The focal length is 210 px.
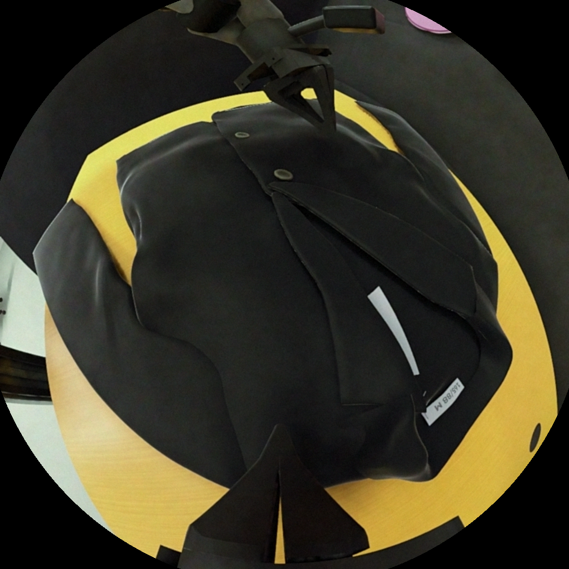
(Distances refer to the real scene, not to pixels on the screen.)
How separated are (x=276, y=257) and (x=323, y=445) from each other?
161mm

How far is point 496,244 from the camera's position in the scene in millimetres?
236

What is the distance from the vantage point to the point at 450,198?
22.3 centimetres

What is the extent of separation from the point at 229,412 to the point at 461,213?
0.36 m

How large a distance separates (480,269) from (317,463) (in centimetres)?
28.0

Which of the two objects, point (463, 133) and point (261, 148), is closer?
point (261, 148)

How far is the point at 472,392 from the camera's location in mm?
137

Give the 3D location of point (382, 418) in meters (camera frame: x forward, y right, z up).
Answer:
(0.112, 0.067, -0.092)

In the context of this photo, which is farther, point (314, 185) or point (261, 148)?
point (261, 148)

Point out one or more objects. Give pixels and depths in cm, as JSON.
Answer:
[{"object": "black long sleeved jacket", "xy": [285, 264], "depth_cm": 18.1}]

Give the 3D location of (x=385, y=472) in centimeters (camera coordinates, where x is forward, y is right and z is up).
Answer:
(9.5, 7.4, -13.6)

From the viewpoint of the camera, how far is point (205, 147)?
0.24 metres

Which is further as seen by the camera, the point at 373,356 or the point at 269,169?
the point at 269,169

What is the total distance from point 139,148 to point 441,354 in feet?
1.86

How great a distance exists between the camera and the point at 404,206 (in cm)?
21.2

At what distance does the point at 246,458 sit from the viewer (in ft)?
0.38

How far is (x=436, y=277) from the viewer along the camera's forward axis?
17.7 cm

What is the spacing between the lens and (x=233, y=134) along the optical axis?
0.26 m
